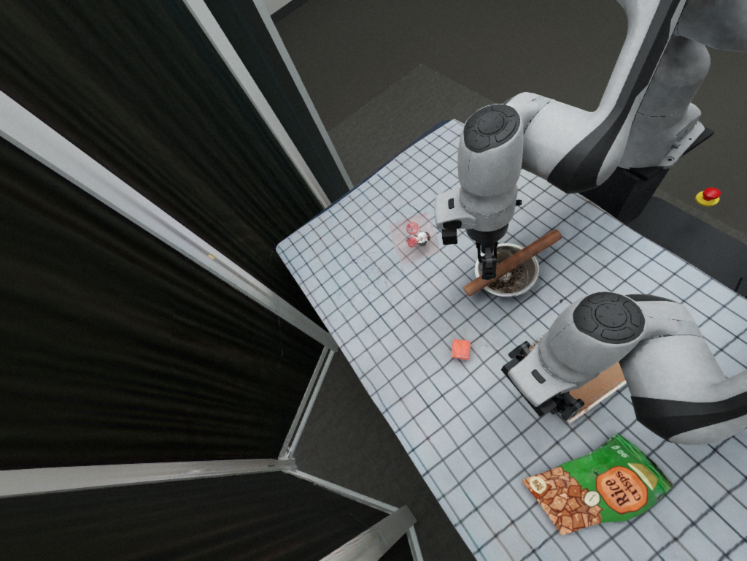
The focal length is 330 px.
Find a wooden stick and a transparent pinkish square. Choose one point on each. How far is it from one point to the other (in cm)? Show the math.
Wooden stick: pixel (525, 254), depth ≈ 74.3 cm
Transparent pinkish square: pixel (416, 240), depth ≈ 83.2 cm
Gap across the image ≈ 23.4 cm
Depth gap = 83.2 − 74.3 = 8.9 cm
Distance = √(gap across the image² + depth gap²) = √(23.4² + 8.9²) = 25.0 cm
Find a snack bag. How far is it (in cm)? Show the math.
Position in the image: (580, 500)
Edges: (547, 514), (653, 461)
Span in pixels = √((653 − 547)² + (514 − 461)²) = 119 px
Physical span ≈ 20.3 cm
Depth = focal length × physical span / span in pixels = 330 × 20.3 / 119 = 56.3 cm
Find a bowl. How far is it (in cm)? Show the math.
Position in the image: (532, 275)
Edges: (496, 295), (539, 268)
Span in pixels = √((539 − 496)² + (295 − 268)²) = 51 px
Physical span ≈ 11.3 cm
Depth = focal length × physical span / span in pixels = 330 × 11.3 / 51 = 73.1 cm
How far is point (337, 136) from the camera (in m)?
2.349
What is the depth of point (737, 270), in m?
1.164
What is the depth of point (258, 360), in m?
1.138
